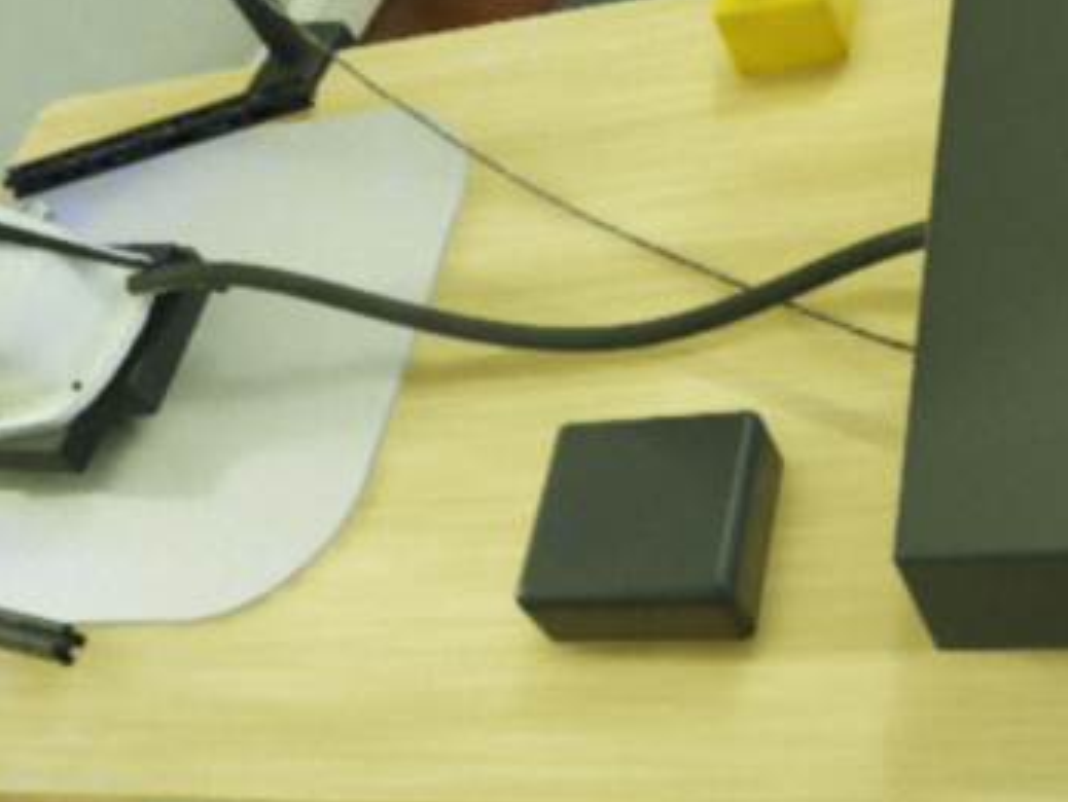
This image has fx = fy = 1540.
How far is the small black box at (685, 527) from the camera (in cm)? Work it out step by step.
Physical size ≈ 12.5 cm
Edge pixels: (534, 527), (774, 527)
Size in pixels = 774 - 534 = 240 px
Depth = focal length * physical size / size in pixels = 1540 * 12.5 / 240 = 80.2 cm
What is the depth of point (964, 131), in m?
0.81
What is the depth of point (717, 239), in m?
0.96
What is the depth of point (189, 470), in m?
0.98
